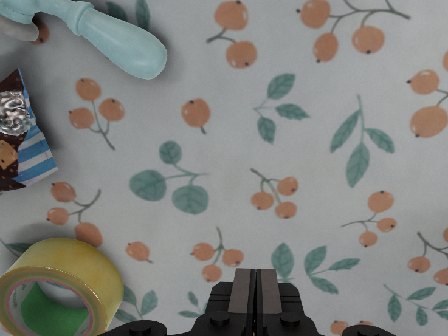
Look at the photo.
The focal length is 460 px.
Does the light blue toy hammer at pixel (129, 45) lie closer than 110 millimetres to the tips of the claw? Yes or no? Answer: no
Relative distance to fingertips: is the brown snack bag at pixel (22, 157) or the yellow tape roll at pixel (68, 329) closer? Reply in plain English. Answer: The brown snack bag — that one's closer.
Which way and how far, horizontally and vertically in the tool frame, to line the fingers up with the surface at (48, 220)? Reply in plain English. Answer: The alignment correction needed for the surface at (48, 220) in the gripper's own frame is 194 millimetres left and 40 millimetres down.
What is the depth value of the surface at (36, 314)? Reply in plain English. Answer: It's roughly 445 millimetres from the lens.
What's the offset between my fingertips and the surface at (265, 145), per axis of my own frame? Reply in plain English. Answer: Approximately 7 millimetres right, 33 millimetres up and 233 millimetres forward.
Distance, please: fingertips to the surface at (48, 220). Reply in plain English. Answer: About 338 millimetres from the surface at (48, 220).
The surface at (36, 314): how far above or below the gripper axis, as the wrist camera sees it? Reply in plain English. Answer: It's 136 millimetres down.
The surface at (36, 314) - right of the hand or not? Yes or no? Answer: no
